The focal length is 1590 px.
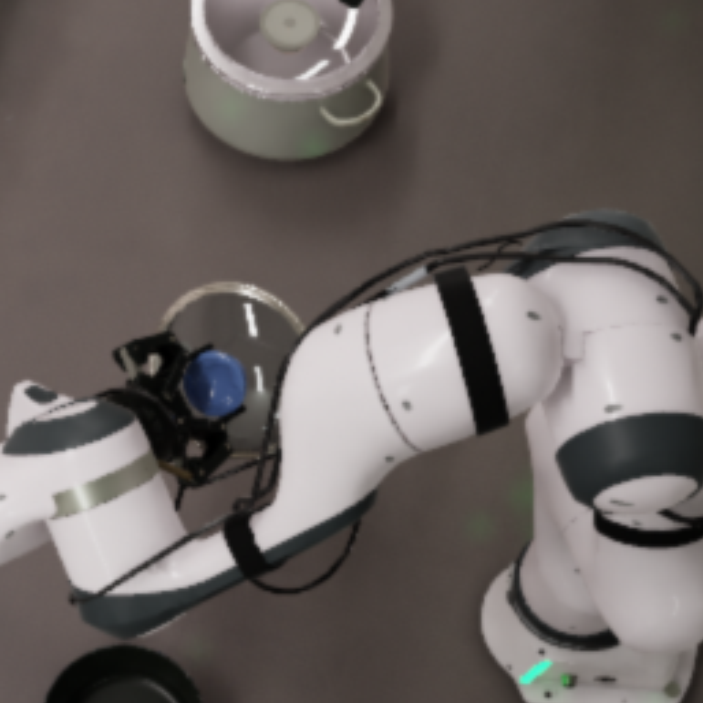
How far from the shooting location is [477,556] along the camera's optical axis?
177.7cm

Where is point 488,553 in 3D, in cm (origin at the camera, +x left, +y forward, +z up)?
(-14.8, 177.9, -22.3)

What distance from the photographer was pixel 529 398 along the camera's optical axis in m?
1.07

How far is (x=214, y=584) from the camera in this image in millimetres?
1167

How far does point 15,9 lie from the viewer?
206.2 cm

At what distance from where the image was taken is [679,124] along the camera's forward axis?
2.06 m

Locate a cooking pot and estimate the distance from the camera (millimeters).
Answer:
(272, 116), 1892 millimeters

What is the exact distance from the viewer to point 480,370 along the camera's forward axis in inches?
41.28

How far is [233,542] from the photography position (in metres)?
1.15

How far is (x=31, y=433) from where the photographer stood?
1185 mm
